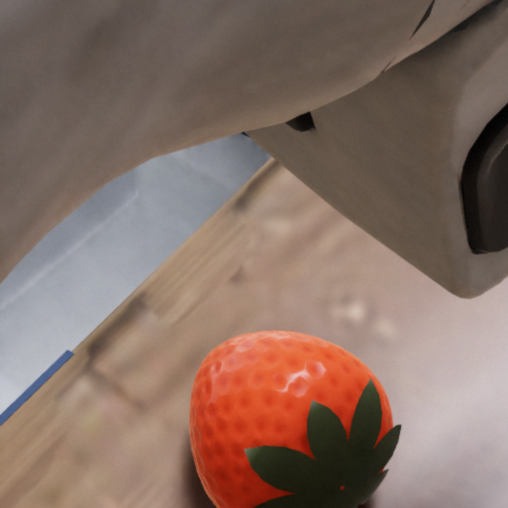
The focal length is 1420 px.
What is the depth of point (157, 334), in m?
0.331
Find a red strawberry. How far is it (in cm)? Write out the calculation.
Position in the image: (272, 433)
Endpoints: (198, 475), (381, 384)
Size in the image = √((381 − 198)² + (475 − 384)²) = 204 px
Real size ≈ 4.1 cm
Depth = focal length × real size ÷ size in the image = 1420 × 4.1 ÷ 204 = 28.5 cm
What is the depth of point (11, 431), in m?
0.313
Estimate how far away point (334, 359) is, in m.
0.282
